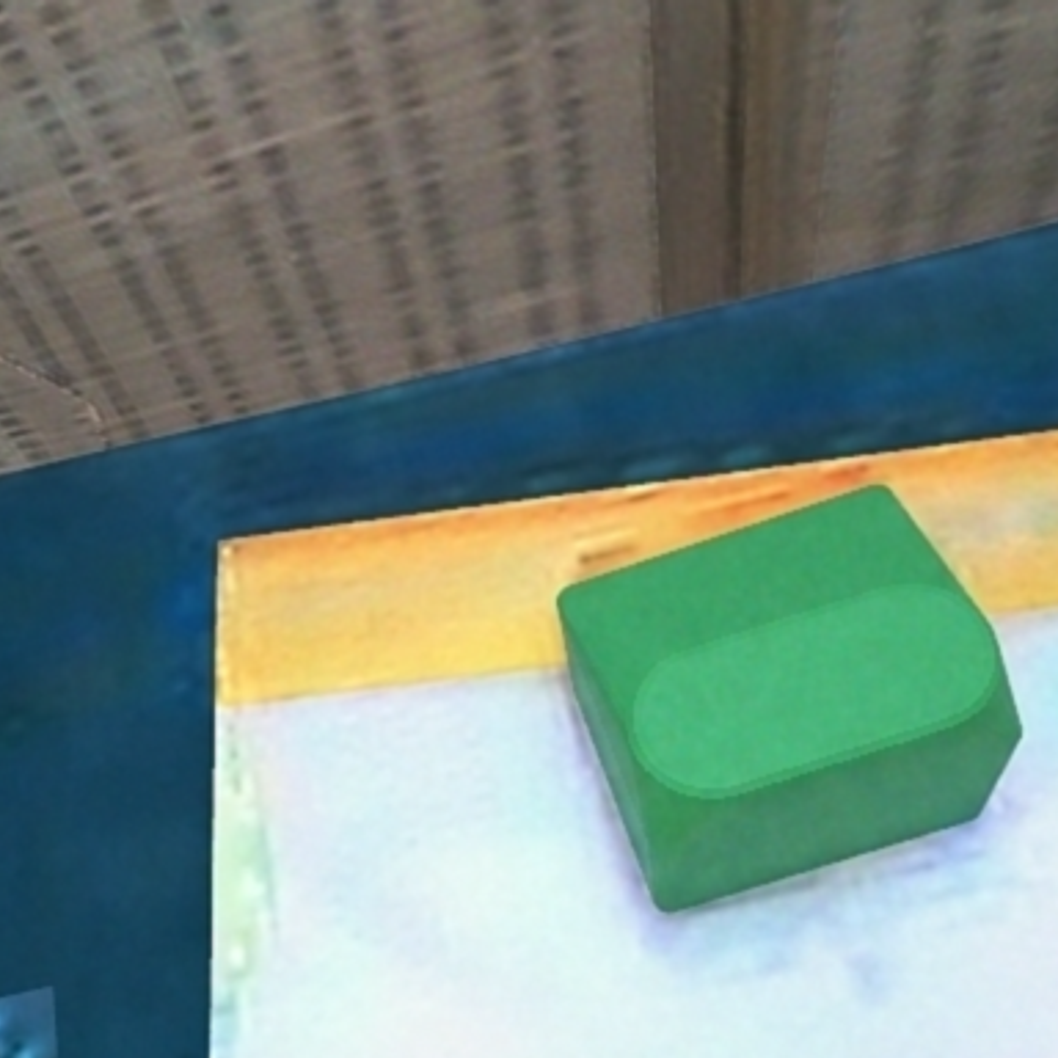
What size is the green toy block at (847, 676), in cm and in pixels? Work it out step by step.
Physical size ≈ 7.2 cm
Edges: (598, 760), (994, 628)
Apparent size = √((994 − 598)² + (760 − 628)²) = 417 px
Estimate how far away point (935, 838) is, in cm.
27.2
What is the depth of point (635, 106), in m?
0.477
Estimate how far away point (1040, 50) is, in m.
0.485
